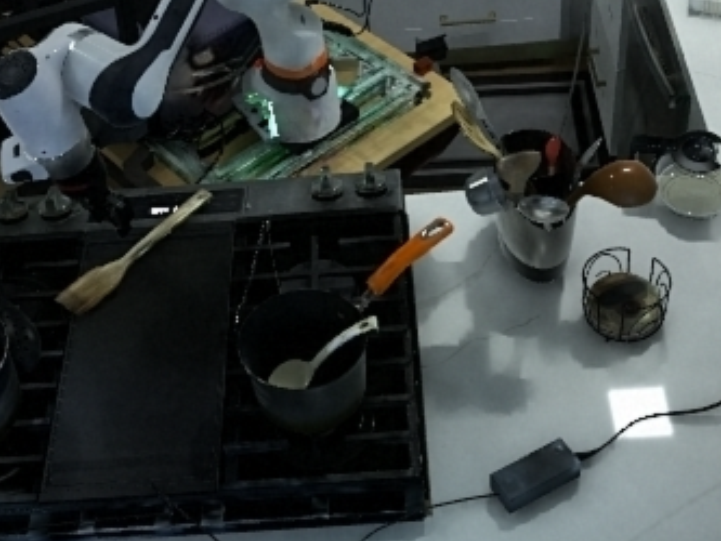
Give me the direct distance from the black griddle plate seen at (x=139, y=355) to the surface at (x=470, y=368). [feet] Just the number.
1.5
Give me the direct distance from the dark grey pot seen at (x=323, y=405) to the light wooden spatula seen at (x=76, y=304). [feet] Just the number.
1.5
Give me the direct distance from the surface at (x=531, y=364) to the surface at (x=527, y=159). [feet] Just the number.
1.0
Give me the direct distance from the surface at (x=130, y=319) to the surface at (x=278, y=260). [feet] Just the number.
0.8
